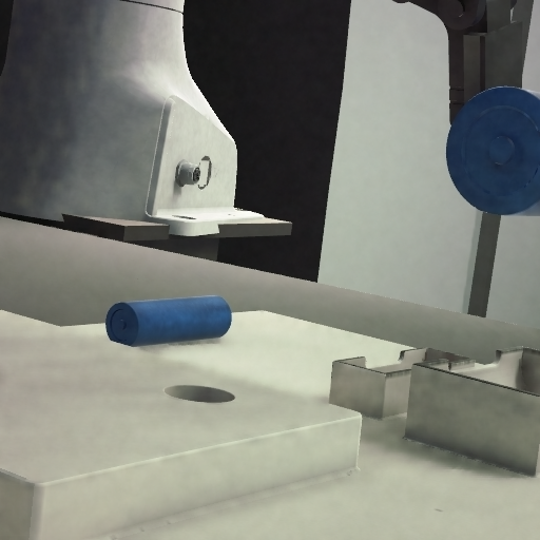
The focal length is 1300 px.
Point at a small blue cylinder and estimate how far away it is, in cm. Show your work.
Position in the image: (145, 317)
Edges: (167, 298), (170, 342)
Apparent size = sqrt((170 - 167)**2 + (342 - 298)**2) = 44 px
True size ~ 1.5 cm
Depth = focal length * true size / apparent size = 1300 * 1.5 / 44 = 44.3 cm
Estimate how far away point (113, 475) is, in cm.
23.8
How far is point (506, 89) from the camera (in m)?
0.333
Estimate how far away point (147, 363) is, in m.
0.331
